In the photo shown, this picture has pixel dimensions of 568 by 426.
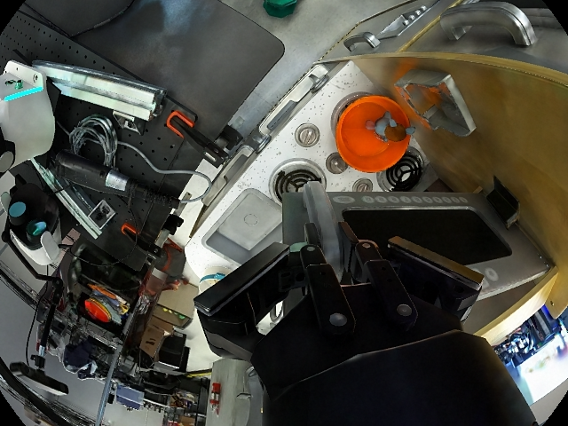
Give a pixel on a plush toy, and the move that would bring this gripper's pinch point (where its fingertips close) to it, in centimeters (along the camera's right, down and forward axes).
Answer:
(392, 130), offset (17.4, -17.0, 21.2)

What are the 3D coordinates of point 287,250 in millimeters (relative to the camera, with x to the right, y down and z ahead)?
(2, 20, 120)

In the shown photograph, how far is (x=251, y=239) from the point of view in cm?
71.5

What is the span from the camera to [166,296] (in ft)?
4.681

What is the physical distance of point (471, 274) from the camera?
0.081 meters

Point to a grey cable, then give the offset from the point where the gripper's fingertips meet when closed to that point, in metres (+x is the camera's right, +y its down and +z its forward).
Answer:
[75, 150], offset (-0.400, -0.126, 0.110)

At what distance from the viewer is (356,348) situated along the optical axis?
64 mm

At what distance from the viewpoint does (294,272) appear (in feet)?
0.391

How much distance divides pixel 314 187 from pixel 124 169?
0.336 meters

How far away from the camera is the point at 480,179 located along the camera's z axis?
25.0 cm

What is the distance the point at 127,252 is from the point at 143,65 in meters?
0.421

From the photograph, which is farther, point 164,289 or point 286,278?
point 164,289

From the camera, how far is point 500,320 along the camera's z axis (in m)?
0.156

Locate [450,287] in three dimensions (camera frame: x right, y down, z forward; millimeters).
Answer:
(75, 33, 81)

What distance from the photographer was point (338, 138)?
41.5 cm

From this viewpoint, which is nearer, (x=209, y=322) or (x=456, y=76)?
(x=209, y=322)

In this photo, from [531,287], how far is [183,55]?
64.2 centimetres

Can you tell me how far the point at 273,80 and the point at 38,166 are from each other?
34.96 inches

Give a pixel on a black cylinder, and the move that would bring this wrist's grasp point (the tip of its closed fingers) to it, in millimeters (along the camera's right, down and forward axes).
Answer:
(65, 167), offset (-401, -93, 90)

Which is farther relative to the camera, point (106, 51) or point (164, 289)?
point (164, 289)
